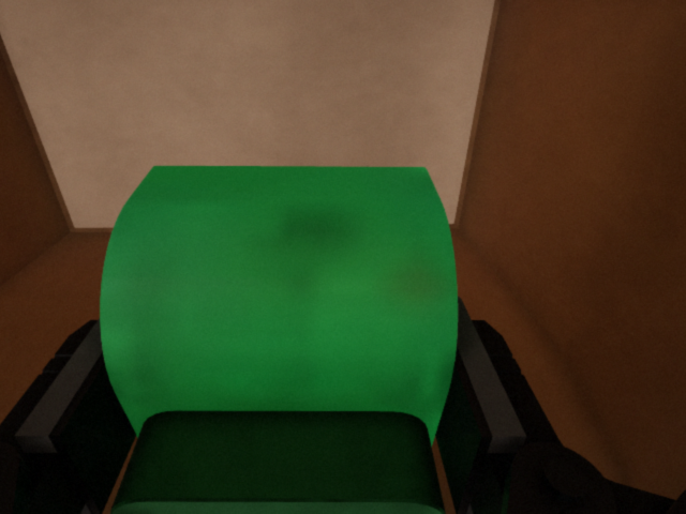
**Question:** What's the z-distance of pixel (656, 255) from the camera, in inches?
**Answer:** Roughly 5.4 in.

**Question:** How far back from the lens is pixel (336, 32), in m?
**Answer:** Roughly 0.225 m.

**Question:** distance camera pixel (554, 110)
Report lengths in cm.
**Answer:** Roughly 18.8 cm.

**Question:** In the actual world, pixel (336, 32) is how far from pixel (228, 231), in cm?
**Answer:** Roughly 19.3 cm.

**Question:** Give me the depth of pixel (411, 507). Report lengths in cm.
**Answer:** Roughly 6.9 cm.

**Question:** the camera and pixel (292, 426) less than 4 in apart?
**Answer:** Yes.

